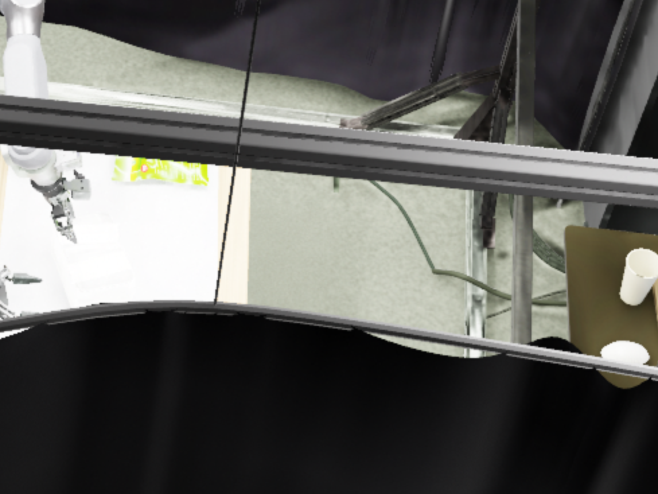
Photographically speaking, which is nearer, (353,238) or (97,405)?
(97,405)

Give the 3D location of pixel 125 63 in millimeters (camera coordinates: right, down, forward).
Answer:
(-597, -538, 5626)

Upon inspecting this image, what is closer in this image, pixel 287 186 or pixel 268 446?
pixel 268 446

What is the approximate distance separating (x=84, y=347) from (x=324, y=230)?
9.848ft

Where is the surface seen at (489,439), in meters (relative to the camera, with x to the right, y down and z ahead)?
(0.206, 0.248, 2.485)

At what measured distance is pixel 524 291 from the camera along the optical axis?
4.292 meters

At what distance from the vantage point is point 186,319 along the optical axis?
2.309 meters

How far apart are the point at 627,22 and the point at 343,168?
2473 millimetres

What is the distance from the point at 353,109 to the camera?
5.627m

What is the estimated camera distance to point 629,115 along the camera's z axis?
501.7 centimetres

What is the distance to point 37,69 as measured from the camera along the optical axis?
4.025 metres

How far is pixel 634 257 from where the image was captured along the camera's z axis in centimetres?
435.0

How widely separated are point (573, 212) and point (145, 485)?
3065mm

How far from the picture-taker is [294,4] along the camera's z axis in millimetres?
5501

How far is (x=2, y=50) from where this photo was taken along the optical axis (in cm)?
559.6

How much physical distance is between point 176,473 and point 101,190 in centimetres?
194.0

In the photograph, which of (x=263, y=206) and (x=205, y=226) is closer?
(x=205, y=226)
